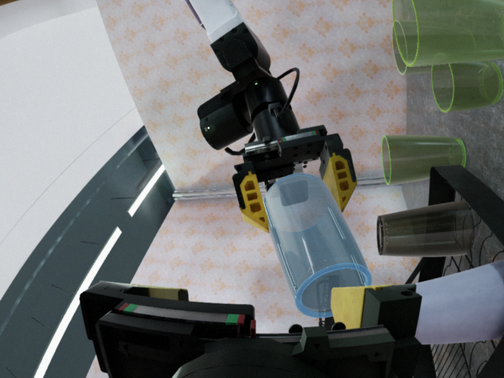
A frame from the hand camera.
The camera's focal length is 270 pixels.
Input: What's the lateral misalignment of the grey clear cup located at (408, 234) relative to the jaws? Answer in cm. A rough figure will do. Reply in plain English.
Output: The side offset from the fingertips to the grey clear cup located at (408, 234) works out to 20cm right.
Input: Left/right offset of the black wire dish rack located at (488, 203) with respect to the end effector? Answer in cm. A rough figure will do. Reply in plain English.
Output: For the fingers to line up with the black wire dish rack located at (488, 203), the hand should shift 25cm right.
Input: Is the gripper's aim off the blue clear cup located at (311, 279) by no more than 2cm?
Output: nope
